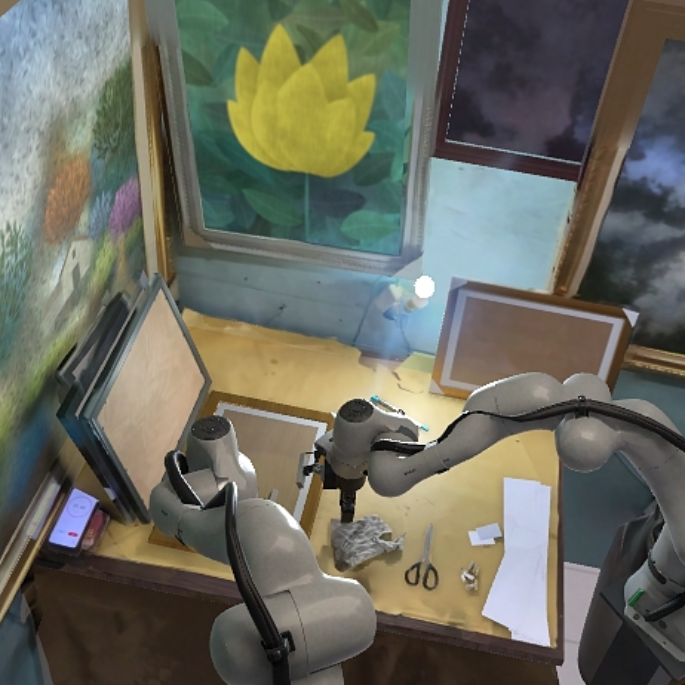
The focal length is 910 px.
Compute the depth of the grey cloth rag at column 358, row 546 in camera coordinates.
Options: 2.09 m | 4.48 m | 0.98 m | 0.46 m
2.09 m
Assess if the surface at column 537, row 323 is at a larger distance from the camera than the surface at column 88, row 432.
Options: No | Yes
Yes
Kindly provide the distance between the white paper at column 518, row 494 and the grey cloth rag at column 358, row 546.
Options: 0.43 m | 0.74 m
0.43 m
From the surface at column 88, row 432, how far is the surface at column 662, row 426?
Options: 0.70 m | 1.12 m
1.12 m
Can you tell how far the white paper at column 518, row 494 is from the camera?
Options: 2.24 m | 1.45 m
2.24 m
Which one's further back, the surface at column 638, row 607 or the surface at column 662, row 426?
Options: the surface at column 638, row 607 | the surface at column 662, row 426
the surface at column 638, row 607
